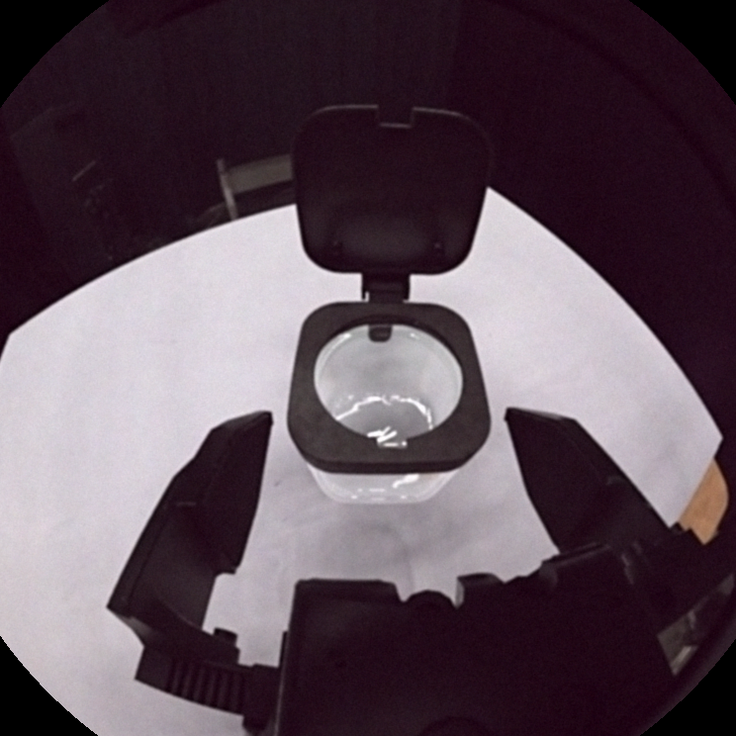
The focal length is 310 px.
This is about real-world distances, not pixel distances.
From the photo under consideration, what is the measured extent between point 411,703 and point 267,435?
0.091 m

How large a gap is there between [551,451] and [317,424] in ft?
0.246

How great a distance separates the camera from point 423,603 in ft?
0.078

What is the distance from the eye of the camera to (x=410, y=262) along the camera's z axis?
13.7cm

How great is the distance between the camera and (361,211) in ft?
0.380

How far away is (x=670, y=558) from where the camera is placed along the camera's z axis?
0.029 metres

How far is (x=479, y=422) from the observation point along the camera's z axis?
10.5 cm

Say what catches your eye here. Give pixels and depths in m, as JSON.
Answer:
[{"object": "clear jar", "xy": [394, 390], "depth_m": 0.197}]

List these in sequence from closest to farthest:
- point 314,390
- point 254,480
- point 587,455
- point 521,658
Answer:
point 521,658 < point 587,455 < point 254,480 < point 314,390

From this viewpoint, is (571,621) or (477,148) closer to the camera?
(571,621)

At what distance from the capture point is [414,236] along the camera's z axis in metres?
0.126

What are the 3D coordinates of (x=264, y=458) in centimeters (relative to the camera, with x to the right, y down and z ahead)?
(-3.3, 2.9, 9.2)

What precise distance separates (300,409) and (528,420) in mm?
77

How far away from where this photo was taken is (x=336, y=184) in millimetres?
106

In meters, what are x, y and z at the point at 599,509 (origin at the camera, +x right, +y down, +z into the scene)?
(0.056, 0.034, 0.056)

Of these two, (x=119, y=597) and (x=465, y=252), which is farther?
(x=465, y=252)

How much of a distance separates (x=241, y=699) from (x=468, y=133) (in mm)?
166

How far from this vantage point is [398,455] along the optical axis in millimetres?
99
